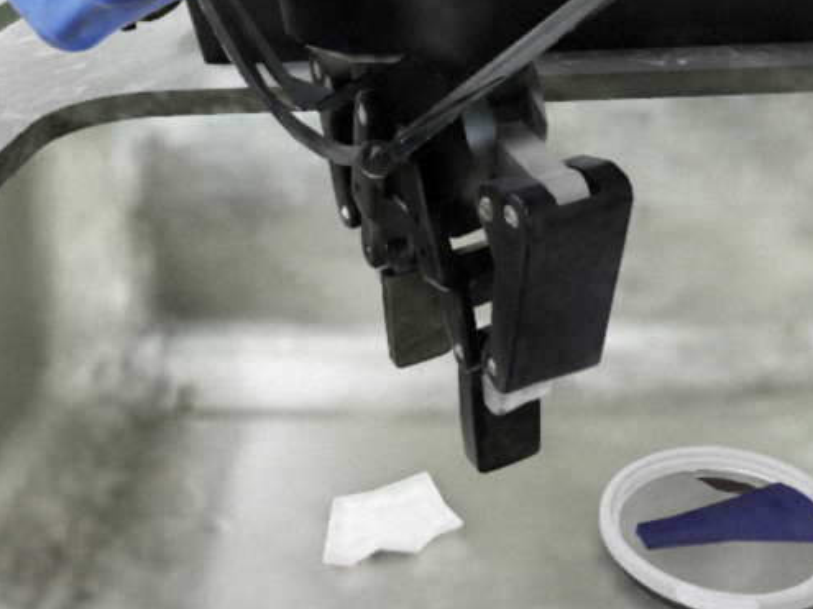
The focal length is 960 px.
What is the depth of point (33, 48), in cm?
51.6
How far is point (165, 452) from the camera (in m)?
0.441
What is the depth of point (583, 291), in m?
0.220
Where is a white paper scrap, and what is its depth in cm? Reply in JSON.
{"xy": [375, 517], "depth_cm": 39.1}
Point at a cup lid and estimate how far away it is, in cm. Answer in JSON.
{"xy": [780, 567], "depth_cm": 34.4}
